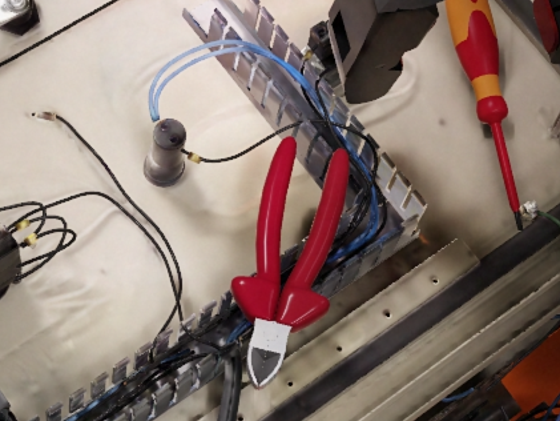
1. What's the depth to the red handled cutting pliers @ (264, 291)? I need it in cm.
about 94.1 cm
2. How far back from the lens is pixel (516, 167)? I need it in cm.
about 106.4 cm
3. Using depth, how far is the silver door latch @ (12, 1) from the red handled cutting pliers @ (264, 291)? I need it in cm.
about 25.6 cm
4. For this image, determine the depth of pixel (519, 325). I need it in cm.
about 102.9 cm
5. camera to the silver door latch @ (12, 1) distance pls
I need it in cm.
about 104.1 cm
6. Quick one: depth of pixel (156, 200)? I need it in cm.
about 102.5 cm
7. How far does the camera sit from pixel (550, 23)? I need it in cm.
about 96.8 cm
